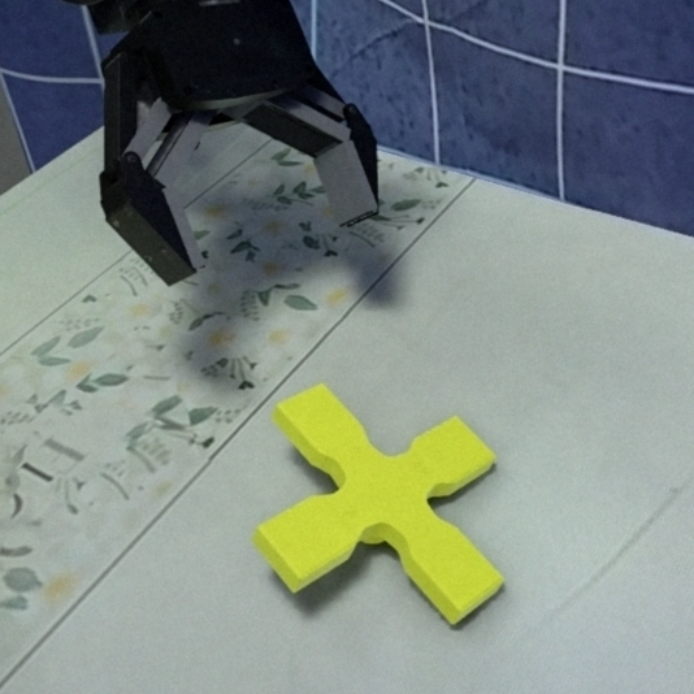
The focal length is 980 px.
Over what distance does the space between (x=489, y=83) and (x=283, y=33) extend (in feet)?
0.76

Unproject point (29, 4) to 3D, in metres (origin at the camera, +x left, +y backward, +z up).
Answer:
(0.258, -0.805, 0.279)

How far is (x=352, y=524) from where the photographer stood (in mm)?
431

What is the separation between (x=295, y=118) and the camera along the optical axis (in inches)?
18.47

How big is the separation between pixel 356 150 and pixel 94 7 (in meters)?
0.14

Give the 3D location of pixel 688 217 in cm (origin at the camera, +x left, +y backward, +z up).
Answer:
(-22.2, -62.6, 8.4)

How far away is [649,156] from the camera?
0.61 metres

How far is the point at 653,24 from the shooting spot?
54.7 centimetres

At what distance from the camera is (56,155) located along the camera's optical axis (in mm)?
909

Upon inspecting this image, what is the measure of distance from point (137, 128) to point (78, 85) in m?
0.46

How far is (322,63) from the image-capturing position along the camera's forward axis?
2.424 feet

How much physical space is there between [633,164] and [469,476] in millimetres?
261

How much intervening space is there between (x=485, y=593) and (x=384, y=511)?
5.6 centimetres

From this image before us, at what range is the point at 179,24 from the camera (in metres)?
0.42

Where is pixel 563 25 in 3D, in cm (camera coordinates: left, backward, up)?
(-13.0, -57.7, 19.3)

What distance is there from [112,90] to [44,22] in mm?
443

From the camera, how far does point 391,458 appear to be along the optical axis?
0.46 metres

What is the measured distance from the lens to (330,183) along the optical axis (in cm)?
49.9
